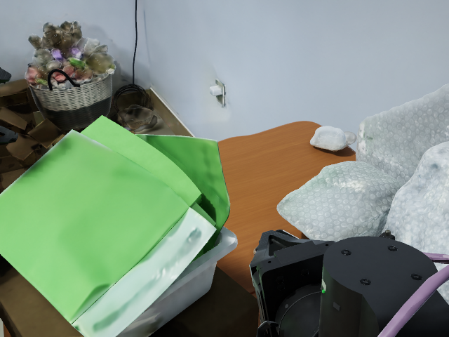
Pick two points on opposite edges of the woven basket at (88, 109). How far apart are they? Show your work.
True size ≈ 38.6 cm
Edges: (33, 99), (111, 99)
Size in pixels = 111 - 33 = 78 px
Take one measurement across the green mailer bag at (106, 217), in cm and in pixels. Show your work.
True size ≈ 16.6 cm
Edges: (36, 288), (151, 173)
Size in pixels = sqrt((151 - 36)^2 + (288 - 173)^2) = 163 px
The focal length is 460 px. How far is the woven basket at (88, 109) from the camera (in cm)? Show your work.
Distance from the camera = focal length * true size / size in pixels = 460 * 38.6 / 78 = 227.6 cm
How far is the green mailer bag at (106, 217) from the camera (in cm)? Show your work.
Distance from the camera = focal length * true size / size in pixels = 460 * 16.6 / 163 = 46.8 cm
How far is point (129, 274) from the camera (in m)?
0.45
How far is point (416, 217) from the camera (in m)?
0.65
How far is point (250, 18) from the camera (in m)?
1.53
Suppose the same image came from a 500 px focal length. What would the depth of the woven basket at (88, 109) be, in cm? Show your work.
Distance from the camera = focal length * true size / size in pixels = 500 * 38.6 / 78 = 247.4 cm
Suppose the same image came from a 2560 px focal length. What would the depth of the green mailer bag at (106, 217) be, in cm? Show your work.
Distance from the camera = focal length * true size / size in pixels = 2560 * 16.6 / 163 = 260.7 cm
